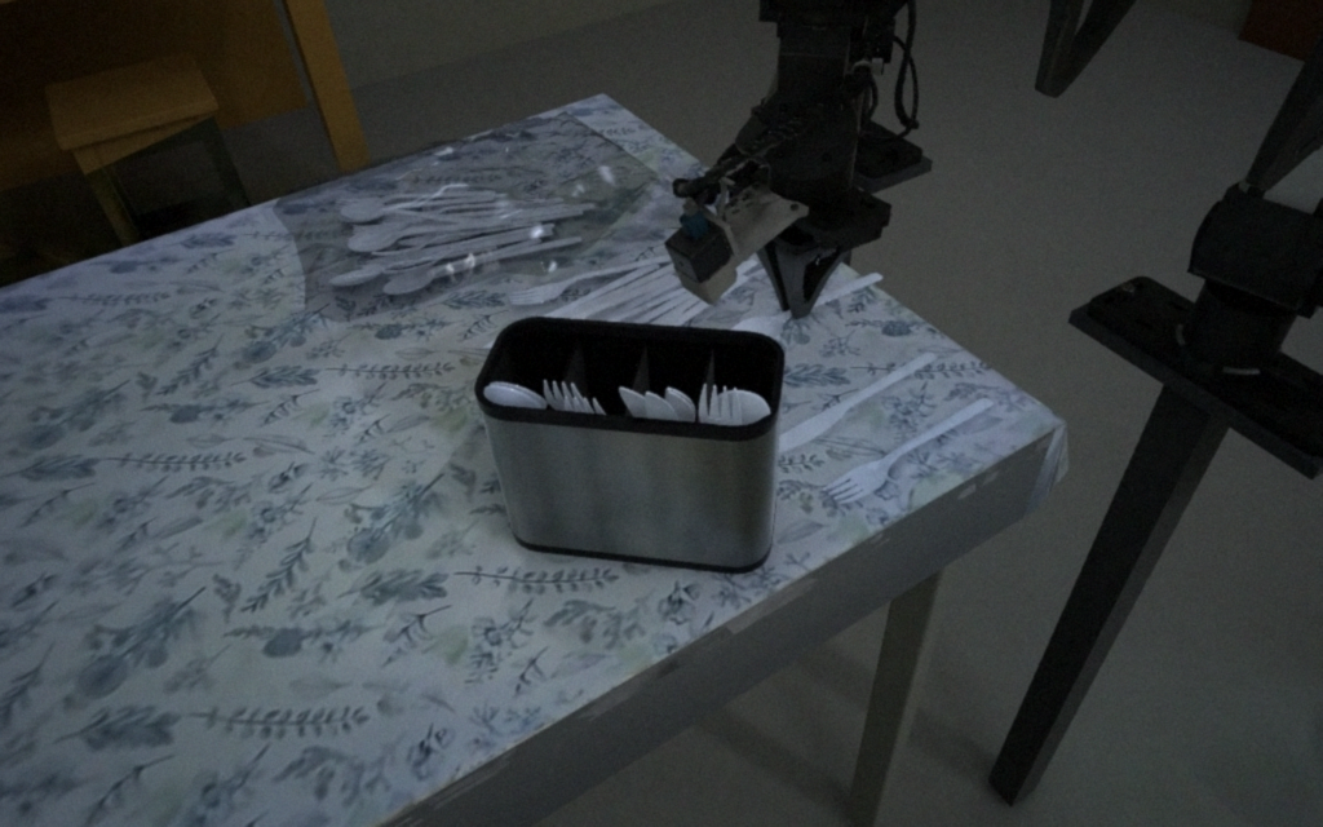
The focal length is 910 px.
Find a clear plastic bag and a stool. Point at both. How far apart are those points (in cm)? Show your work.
Clear plastic bag: at (491, 172), depth ≈ 91.6 cm
Stool: at (110, 137), depth ≈ 179.4 cm
Offset in the image plane ≈ 96.4 cm
Depth offset = 179.4 − 91.6 = 87.8 cm
Distance = √(offset in the image plane² + depth offset²) = √(96.4² + 87.8²) = 130.4 cm
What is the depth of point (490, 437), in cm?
54.0
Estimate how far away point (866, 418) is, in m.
0.679
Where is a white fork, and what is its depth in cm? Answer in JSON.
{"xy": [547, 293], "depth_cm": 80.9}
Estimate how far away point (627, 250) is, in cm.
85.7
